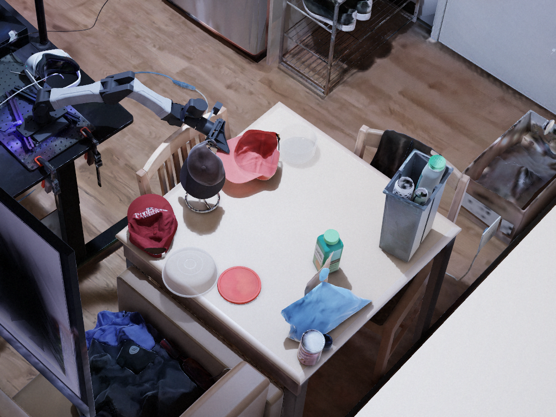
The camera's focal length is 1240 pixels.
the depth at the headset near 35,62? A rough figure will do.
Approximately 16 feet.
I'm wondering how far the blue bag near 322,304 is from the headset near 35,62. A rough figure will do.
Roughly 5 feet.
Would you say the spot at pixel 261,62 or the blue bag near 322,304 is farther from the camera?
The spot at pixel 261,62.
